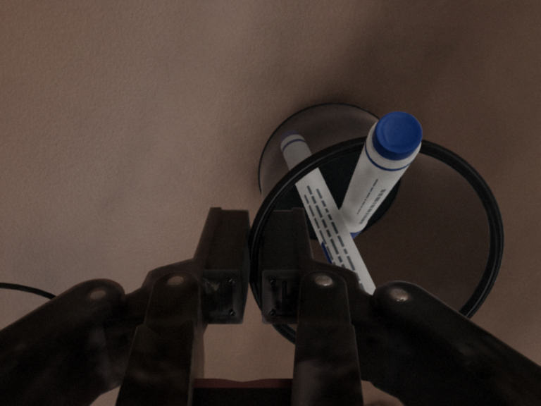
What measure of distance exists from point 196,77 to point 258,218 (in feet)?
0.431

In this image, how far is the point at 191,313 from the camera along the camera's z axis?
0.308 ft

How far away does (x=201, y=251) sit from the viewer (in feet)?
0.419

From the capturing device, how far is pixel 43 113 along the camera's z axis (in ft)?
0.795

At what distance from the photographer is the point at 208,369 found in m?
0.315

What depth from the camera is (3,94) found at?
0.782 ft

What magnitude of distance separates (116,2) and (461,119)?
0.206 metres

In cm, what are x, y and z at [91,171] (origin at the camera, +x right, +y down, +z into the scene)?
(-11.3, -2.0, 25.6)

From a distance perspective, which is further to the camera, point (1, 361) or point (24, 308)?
point (24, 308)

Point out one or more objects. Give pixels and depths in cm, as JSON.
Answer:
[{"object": "white marker", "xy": [378, 156], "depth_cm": 10.2}]

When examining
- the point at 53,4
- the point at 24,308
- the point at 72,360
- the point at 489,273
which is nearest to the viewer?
the point at 72,360

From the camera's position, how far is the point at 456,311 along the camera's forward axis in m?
0.094

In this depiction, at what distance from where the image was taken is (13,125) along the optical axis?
0.245 m

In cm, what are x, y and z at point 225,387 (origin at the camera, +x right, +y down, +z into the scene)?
(-0.9, 3.6, 7.8)

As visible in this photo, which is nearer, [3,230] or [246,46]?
[246,46]

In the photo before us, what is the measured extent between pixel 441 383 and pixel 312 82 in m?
0.182

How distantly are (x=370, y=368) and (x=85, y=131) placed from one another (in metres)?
0.216

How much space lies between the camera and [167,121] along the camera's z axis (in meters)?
0.243
